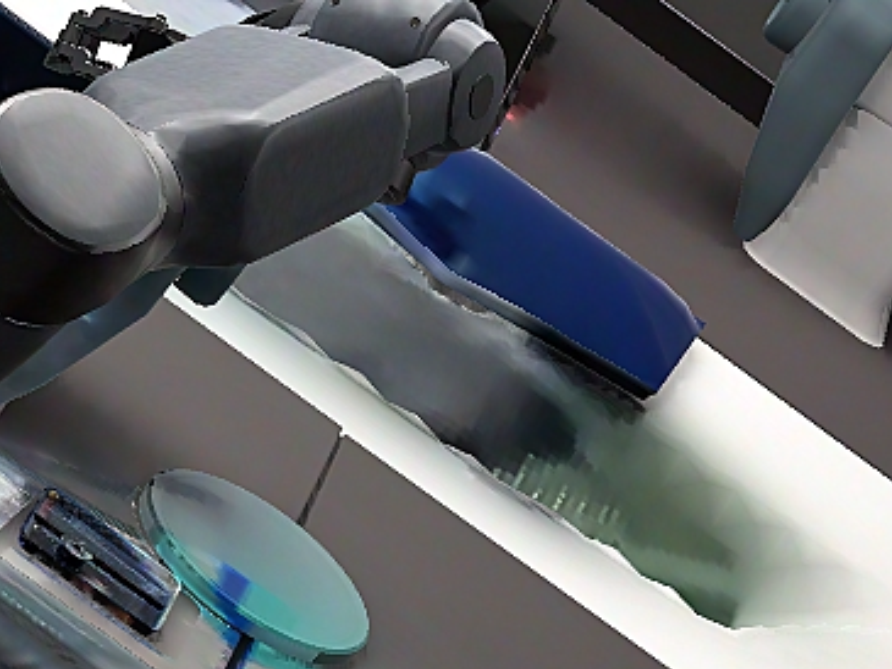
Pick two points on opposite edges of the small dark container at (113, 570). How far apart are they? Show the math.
Real span ≈ 9.3 cm
Edge pixels: (29, 511), (168, 612)
Span in pixels = √((168 − 29)² + (612 − 511)²) = 172 px
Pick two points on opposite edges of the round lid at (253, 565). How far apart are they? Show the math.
Real span ≈ 15.0 cm
Edge pixels: (149, 482), (358, 650)
Span in pixels = √((358 − 149)² + (650 − 482)²) = 268 px
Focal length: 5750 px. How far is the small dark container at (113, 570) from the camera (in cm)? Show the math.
Depth = focal length × real span ÷ span in pixels = 5750 × 9.3 ÷ 172 = 310.9 cm
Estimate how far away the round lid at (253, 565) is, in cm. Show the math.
Depth = focal length × real span ÷ span in pixels = 5750 × 15.0 ÷ 268 = 321.8 cm
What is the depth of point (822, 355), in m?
4.13
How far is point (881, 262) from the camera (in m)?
4.20
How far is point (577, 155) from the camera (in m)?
4.15
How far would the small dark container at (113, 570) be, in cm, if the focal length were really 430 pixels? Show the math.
Depth = focal length × real span ÷ span in pixels = 430 × 9.3 ÷ 172 = 23.3 cm
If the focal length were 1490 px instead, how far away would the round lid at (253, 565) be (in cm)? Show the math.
Depth = focal length × real span ÷ span in pixels = 1490 × 15.0 ÷ 268 = 83.4 cm
